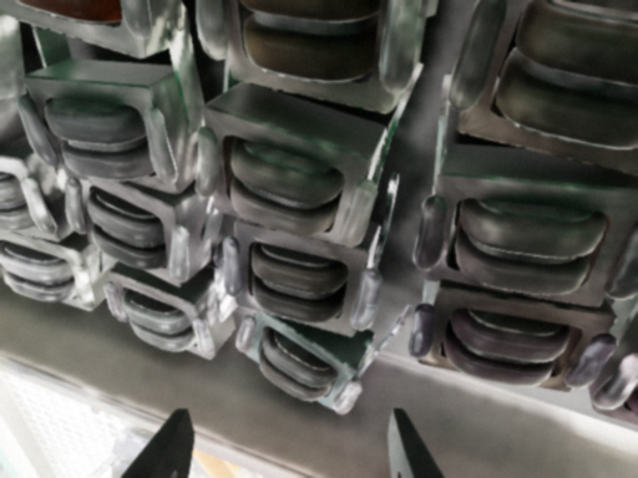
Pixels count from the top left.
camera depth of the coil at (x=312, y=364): 15 centimeters
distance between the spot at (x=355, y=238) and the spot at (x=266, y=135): 4 centimeters
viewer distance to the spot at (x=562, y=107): 8 centimeters
